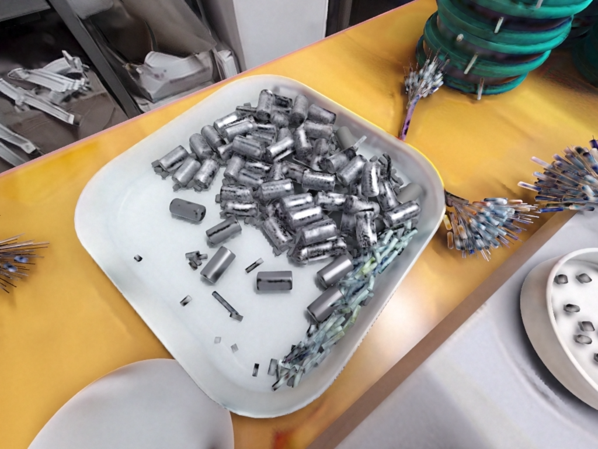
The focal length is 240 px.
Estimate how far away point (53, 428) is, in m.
0.07
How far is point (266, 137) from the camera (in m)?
0.13
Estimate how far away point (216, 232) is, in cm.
10.8
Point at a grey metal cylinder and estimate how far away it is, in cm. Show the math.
Location: (272, 192)
Opposite edges: (261, 192), (293, 186)
Size in pixels = sqrt((293 - 261)^2 + (192 - 186)^2) = 33 px
Physical size ≈ 1.6 cm
Depth = focal length * physical size / size in pixels = 240 * 1.6 / 33 = 11.6 cm
